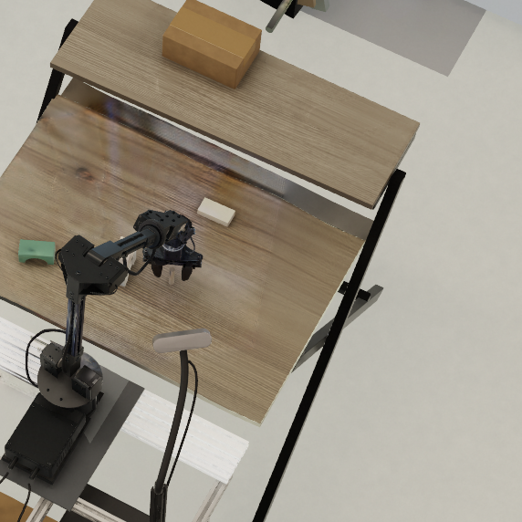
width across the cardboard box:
0.12 m
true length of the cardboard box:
0.16 m
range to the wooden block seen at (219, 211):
3.61 m
